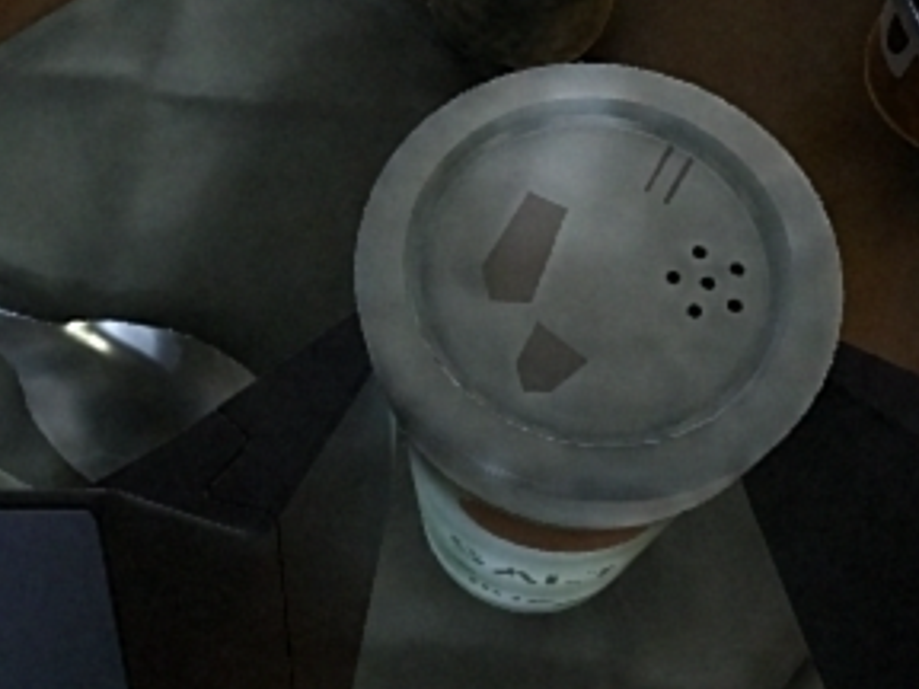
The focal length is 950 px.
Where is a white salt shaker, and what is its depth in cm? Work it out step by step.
Location: (521, 272)
Endpoints: (405, 442), (777, 140)
Span in the image = sqrt((777 - 405)^2 + (442 - 140)^2) = 479 px
Actual span: about 4.2 cm
Distance from the camera = focal length * actual span / span in the image = 950 * 4.2 / 479 = 8.3 cm
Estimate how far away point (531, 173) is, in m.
0.086
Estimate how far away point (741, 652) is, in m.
0.159
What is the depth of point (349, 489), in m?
0.081
